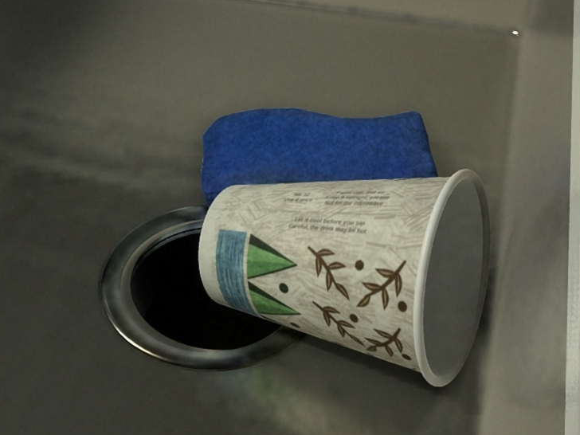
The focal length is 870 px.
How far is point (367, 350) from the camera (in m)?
0.369
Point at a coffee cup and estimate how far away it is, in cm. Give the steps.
Position in the image: (305, 253)
Opposite edges: (207, 294), (488, 275)
Apparent size = √((488 - 207)² + (294 - 275)²) = 282 px
True size ≈ 13.0 cm
Distance from the camera = focal length · true size / apparent size = 870 · 13.0 / 282 = 40.1 cm
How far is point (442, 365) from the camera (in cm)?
38.1
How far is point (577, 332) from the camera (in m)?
0.186
